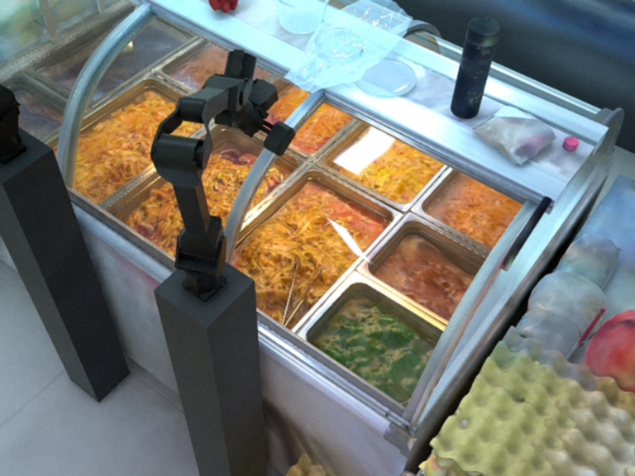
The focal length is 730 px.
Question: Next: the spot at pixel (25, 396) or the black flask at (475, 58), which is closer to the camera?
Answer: black flask at (475, 58)

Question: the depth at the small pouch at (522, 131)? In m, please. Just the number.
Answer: 1.5

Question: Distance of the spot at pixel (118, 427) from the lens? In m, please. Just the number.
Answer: 2.3

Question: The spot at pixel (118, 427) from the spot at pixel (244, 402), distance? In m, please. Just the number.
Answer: 0.8

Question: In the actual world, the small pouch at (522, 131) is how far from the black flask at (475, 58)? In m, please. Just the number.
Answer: 0.2

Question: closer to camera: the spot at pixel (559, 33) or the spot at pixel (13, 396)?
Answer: spot at pixel (13, 396)

